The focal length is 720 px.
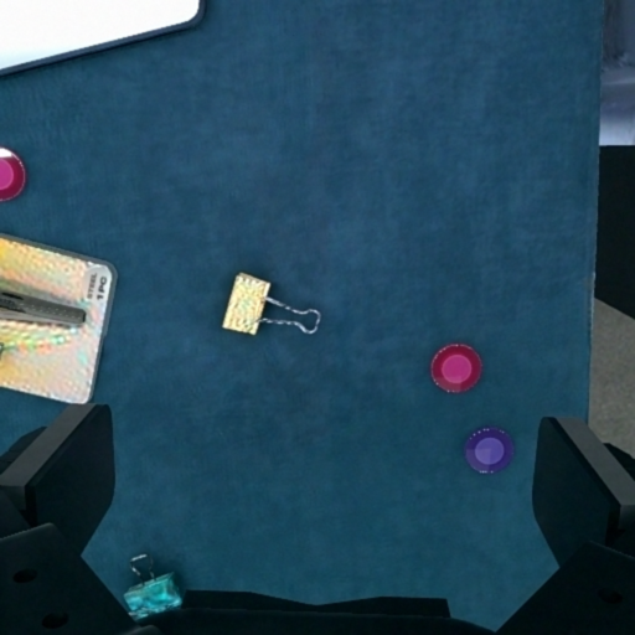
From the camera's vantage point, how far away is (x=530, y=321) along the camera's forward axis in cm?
43.7

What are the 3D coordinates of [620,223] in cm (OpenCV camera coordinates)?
(26.3, -8.1, 62.4)

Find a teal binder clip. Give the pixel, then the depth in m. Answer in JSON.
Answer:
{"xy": [163, 597], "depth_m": 0.466}

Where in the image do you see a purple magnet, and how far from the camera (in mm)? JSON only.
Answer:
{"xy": [485, 440], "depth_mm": 447}

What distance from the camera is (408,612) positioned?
8.3cm

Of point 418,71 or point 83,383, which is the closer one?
point 418,71

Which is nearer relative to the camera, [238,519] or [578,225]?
[578,225]

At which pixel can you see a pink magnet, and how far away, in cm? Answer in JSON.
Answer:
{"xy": [455, 362], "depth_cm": 43.5}

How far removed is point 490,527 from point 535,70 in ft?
0.928

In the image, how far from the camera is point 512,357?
0.442 metres

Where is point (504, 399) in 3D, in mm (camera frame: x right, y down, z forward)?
(116, 51, 448)

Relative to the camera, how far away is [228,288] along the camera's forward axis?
43.3 centimetres

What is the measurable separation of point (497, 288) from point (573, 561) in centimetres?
36.2

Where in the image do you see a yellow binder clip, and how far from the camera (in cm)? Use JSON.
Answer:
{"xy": [238, 319], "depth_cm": 42.4}

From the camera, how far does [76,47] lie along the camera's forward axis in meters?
0.397

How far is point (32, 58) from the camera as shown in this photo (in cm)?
39.8

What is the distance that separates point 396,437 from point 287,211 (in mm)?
157

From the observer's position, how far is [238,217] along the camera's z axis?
16.66 inches

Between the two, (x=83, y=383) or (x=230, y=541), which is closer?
(x=83, y=383)

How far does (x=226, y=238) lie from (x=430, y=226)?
0.121 metres

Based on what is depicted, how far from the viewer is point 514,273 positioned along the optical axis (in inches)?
16.92
